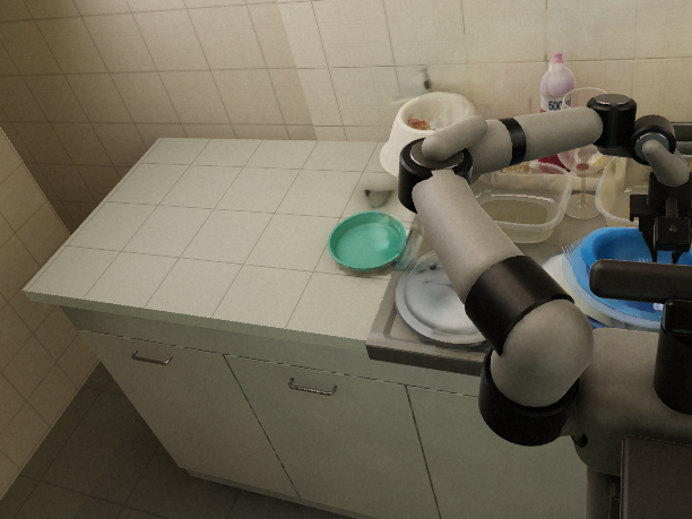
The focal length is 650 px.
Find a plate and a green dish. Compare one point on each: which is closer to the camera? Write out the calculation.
Plate: pixel (624, 318), depth ≈ 94.6 cm
Green dish: pixel (355, 249), depth ≈ 128.6 cm
Compare the depths: 94.6 < 128.6
Closer: plate
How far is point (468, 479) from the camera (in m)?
1.412
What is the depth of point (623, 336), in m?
0.662
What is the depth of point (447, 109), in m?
1.379
